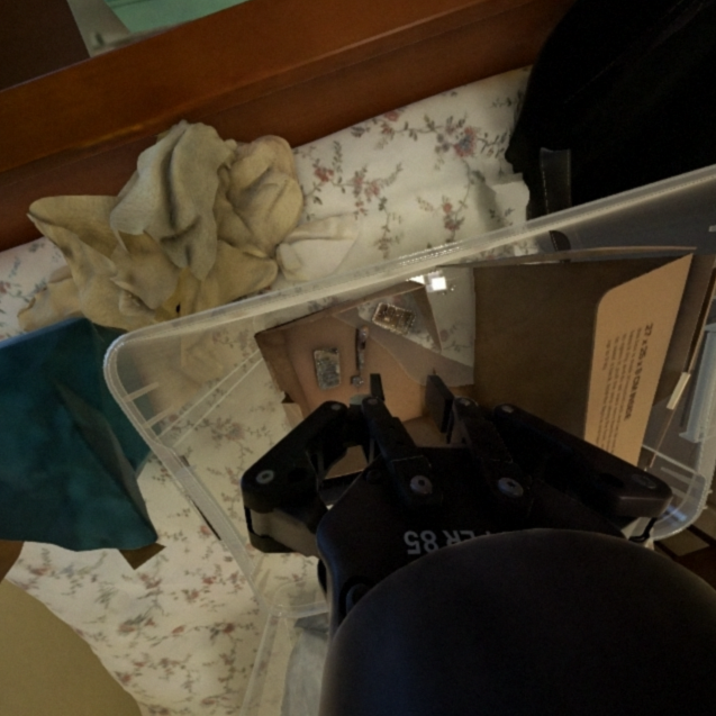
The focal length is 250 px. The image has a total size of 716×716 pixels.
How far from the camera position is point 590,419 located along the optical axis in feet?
0.820

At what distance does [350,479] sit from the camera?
45.1 centimetres

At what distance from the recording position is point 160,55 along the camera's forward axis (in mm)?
245

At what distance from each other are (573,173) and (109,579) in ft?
3.650

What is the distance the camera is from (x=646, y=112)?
0.243 m

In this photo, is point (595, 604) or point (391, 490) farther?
point (391, 490)

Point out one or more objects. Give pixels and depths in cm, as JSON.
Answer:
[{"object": "cream cloth", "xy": [187, 251], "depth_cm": 28.3}, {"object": "crumpled off-white cloth", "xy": [307, 254], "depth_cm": 39.6}, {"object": "brown cardboard box", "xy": [553, 334], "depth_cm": 33.6}]

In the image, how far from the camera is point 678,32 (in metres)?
0.201

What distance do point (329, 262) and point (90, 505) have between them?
1.417ft

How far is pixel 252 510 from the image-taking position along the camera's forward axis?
77mm

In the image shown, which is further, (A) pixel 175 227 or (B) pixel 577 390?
(B) pixel 577 390

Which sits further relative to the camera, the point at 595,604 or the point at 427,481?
the point at 427,481

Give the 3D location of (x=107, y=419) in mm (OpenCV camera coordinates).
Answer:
(-345, 85, 341)

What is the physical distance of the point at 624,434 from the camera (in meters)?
0.274

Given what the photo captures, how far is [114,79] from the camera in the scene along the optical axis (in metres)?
0.249

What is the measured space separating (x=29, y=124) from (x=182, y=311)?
0.220 metres

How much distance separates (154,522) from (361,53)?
858 millimetres

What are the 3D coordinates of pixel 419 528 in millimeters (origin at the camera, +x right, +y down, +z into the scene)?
(16, 45, 65)
